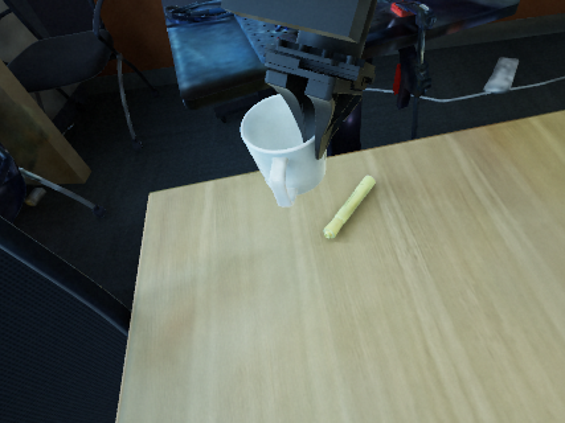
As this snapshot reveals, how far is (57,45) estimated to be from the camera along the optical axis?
1.717m

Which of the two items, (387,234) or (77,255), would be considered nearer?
(387,234)

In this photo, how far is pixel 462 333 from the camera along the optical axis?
1.249 feet

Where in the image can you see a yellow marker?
(344, 213)

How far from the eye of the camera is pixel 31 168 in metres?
1.706

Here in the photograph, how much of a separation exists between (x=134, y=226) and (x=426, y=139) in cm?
132.5

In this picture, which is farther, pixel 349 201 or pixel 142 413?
pixel 349 201

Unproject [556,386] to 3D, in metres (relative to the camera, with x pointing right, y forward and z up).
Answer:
(0.270, 0.338, -0.173)

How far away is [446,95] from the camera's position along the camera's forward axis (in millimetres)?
1783

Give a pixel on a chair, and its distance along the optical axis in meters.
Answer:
(73, 48), 1.669 meters

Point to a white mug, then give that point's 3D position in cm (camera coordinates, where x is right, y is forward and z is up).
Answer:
[271,148], at (-1.3, 44.4, 8.0)

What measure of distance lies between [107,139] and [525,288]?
6.816 feet

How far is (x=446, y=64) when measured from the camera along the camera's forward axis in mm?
1954

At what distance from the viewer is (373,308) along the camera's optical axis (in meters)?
0.412

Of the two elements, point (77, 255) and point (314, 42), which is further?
point (77, 255)

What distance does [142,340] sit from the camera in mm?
430

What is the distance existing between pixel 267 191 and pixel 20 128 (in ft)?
4.888

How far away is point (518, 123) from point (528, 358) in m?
0.388

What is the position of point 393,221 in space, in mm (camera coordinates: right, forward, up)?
(156, 484, -14)

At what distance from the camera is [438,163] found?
21.18 inches
